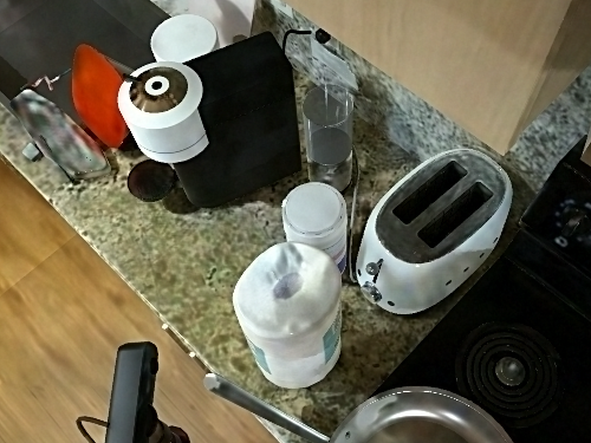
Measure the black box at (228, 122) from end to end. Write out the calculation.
True size ≈ 27.9 cm
Opposite edges: (139, 147), (296, 103)
Size in the image = √((296 - 139)² + (147 - 103)²) = 163 px
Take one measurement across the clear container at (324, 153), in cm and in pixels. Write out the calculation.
True size ≈ 8.5 cm
Opposite edges: (306, 155), (352, 152)
Size in the image = √((352 - 306)² + (155 - 152)²) = 46 px
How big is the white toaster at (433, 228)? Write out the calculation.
True size ≈ 31.7 cm
Opposite edges: (365, 297), (498, 164)
Size in the image = √((498 - 365)² + (297 - 164)²) = 188 px
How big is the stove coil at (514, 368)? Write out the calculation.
True size ≈ 13.7 cm
Opposite edges: (488, 408), (532, 342)
Size in the image = √((532 - 488)² + (408 - 342)²) = 79 px
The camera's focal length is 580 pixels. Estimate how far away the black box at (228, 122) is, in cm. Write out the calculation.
Distance = focal length × true size / size in the image = 580 × 27.9 / 163 = 99.3 cm
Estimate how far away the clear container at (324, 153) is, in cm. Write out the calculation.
Distance = focal length × true size / size in the image = 580 × 8.5 / 46 = 107.2 cm
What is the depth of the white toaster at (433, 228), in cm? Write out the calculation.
Distance = focal length × true size / size in the image = 580 × 31.7 / 188 = 97.8 cm
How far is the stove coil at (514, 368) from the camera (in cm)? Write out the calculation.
Distance = focal length × true size / size in the image = 580 × 13.7 / 79 = 100.6 cm
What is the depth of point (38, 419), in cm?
188.7
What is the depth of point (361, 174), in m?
1.21
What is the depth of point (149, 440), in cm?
59.8
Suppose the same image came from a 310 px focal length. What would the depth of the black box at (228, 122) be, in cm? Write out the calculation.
Distance = focal length × true size / size in the image = 310 × 27.9 / 163 = 53.1 cm
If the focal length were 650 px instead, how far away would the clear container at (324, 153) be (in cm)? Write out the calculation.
Distance = focal length × true size / size in the image = 650 × 8.5 / 46 = 120.1 cm
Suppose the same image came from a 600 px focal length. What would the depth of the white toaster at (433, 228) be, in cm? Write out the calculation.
Distance = focal length × true size / size in the image = 600 × 31.7 / 188 = 101.2 cm
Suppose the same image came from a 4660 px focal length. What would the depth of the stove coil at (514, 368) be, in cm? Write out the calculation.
Distance = focal length × true size / size in the image = 4660 × 13.7 / 79 = 808.1 cm
